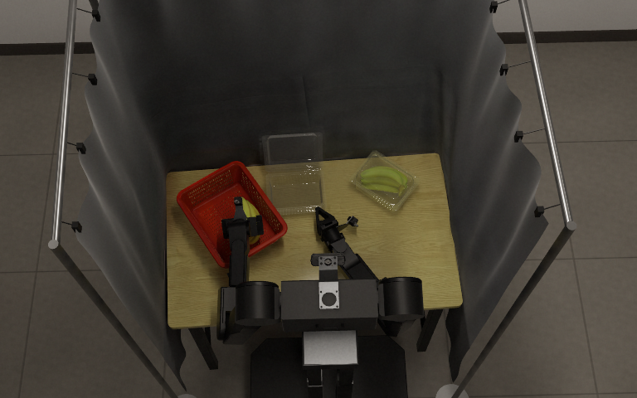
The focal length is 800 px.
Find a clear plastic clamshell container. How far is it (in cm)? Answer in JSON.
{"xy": [380, 177], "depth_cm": 281.5}
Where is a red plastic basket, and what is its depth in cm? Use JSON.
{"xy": [181, 201], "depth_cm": 276.6}
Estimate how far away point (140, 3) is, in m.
2.13
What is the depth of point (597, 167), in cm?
377.3
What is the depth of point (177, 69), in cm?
242.8
